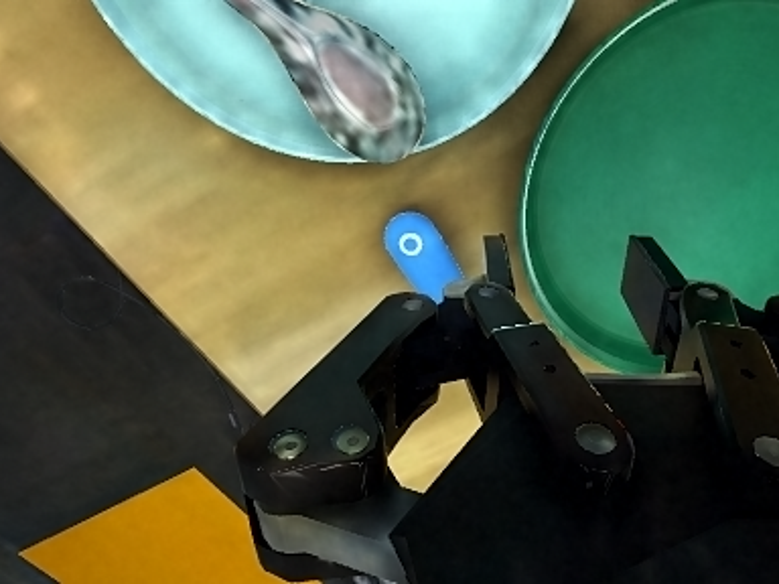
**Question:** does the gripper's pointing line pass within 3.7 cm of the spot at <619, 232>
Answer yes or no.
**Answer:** no

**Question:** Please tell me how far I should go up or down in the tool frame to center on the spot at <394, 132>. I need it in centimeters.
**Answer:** up 3.0 cm

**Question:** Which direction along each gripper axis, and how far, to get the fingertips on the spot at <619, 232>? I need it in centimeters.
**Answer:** right 4.3 cm; down 2.0 cm; forward 7.7 cm

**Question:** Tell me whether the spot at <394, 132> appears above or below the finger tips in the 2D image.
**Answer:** above

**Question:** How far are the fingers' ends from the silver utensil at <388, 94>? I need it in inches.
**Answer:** 3.9 in

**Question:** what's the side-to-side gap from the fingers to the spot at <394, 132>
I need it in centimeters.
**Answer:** left 6.1 cm

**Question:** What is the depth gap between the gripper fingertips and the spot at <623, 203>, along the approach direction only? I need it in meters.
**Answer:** 0.078 m

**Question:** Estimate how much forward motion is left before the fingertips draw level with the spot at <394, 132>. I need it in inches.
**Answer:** 2.3 in

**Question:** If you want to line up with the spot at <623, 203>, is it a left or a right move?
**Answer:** right

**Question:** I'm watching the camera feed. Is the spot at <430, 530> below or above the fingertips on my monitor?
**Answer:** below

